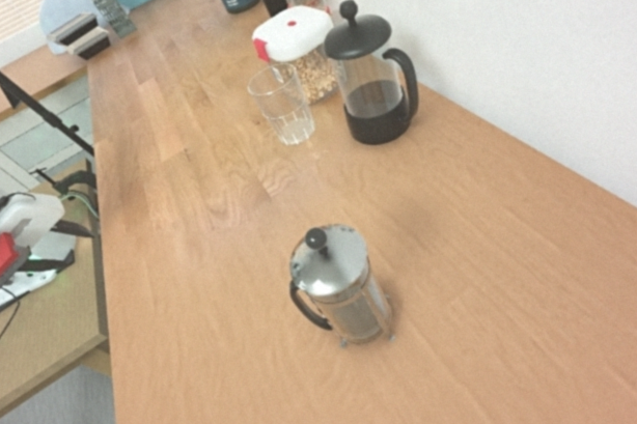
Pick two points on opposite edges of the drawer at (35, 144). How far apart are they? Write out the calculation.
Physical size ≈ 12.7 cm
Opposite edges: (28, 130), (44, 159)
Apparent size = sqrt((44 - 28)^2 + (159 - 130)^2) = 33 px
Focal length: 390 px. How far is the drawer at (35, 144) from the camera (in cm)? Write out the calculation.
Distance = focal length * physical size / apparent size = 390 * 12.7 / 33 = 150.1 cm
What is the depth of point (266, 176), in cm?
68.7
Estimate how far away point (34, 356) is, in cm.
77.9
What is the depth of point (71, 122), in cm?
151.0
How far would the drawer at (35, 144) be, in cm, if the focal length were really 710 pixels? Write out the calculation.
Distance = focal length * physical size / apparent size = 710 * 12.7 / 33 = 273.2 cm
